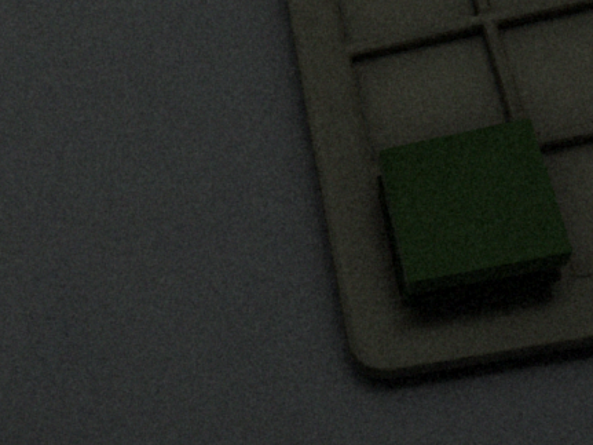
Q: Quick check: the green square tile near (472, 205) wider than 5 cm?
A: No
